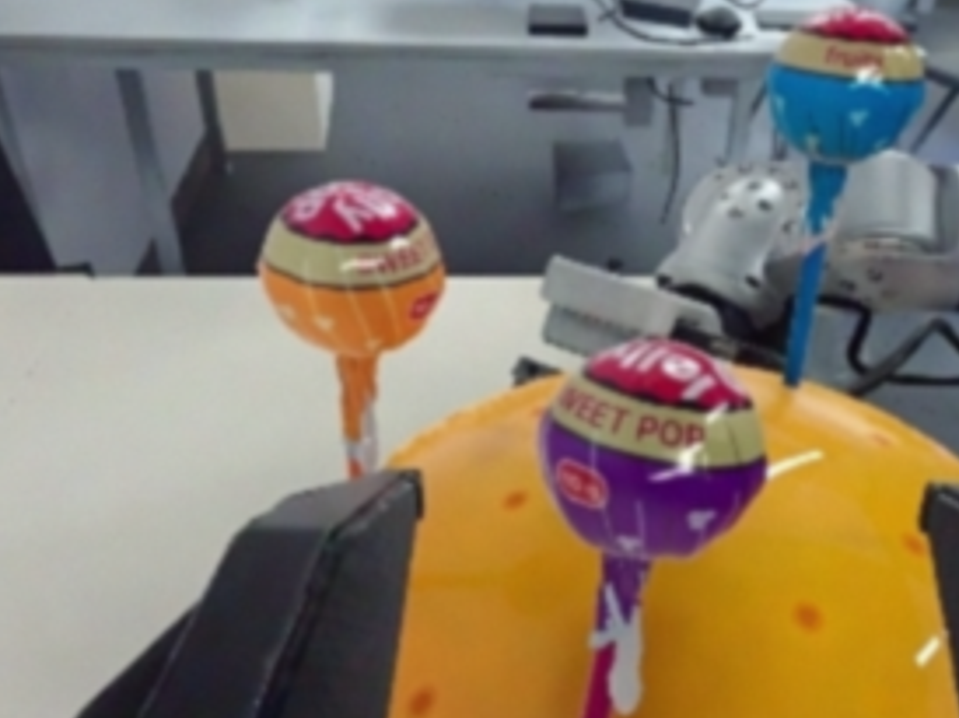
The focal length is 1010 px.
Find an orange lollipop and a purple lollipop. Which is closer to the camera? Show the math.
Orange lollipop: pixel (386, 271), depth ≈ 14.1 cm
Purple lollipop: pixel (666, 415), depth ≈ 10.5 cm
Comparison: 10.5 < 14.1
Closer: purple lollipop
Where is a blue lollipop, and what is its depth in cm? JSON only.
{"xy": [855, 82], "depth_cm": 16.1}
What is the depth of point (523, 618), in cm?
16.4
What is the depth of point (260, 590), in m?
0.069
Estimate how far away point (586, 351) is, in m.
0.341
